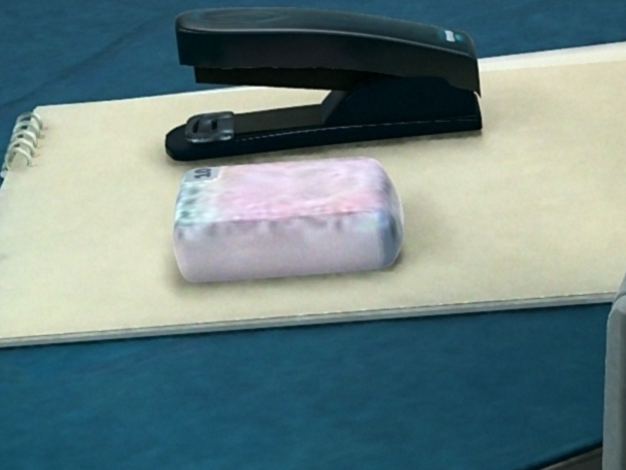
| the black stapler at <436, 70> z distance from camera | 95.5 cm |
| spatial distance the spot at <603, 47> to the spot at <219, 267> | 24.9 cm |
| farther one between the spot at <219, 267> and the spot at <603, 47> | The spot at <603, 47> |
| depth of the spot at <311, 263> | 86.2 cm |
| measured depth of the spot at <341, 299> | 84.5 cm |
| viewer distance to the spot at <525, 191> | 91.1 cm |
| camera-to-spot at <402, 134> distance | 96.4 cm |
